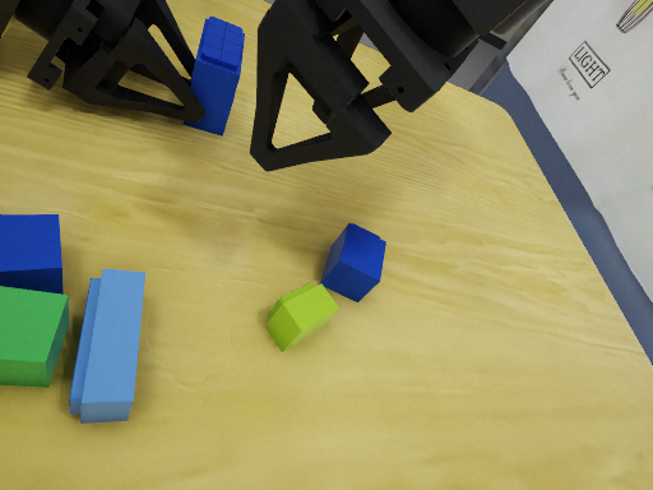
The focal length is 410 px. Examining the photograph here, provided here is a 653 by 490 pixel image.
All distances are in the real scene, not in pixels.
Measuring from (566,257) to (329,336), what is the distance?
0.349 metres

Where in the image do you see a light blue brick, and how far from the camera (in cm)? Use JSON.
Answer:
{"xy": [111, 303], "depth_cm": 19.4}

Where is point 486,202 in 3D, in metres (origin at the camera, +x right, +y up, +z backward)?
(0.183, 0.049, -0.473)

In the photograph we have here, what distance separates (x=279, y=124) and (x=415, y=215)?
15.4 centimetres

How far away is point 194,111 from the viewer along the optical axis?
0.315 meters

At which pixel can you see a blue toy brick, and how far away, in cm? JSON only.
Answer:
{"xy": [217, 64], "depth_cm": 29.4}

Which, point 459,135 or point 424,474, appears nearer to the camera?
point 424,474

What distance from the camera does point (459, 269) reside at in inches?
14.87

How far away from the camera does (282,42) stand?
6.26 inches

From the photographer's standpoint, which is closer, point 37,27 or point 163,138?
point 37,27

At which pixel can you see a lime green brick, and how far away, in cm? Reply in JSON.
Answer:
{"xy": [300, 305], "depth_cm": 23.9}

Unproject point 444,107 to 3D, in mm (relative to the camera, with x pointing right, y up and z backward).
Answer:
(164, 191, -576)

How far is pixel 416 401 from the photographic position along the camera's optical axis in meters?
0.275

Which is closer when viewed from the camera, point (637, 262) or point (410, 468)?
point (410, 468)

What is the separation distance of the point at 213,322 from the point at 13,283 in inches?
3.88

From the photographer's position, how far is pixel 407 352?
0.968ft

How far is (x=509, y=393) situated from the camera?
0.316 meters

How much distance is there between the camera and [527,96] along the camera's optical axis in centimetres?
74.7

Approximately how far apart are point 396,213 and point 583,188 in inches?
15.20

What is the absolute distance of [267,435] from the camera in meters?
0.221
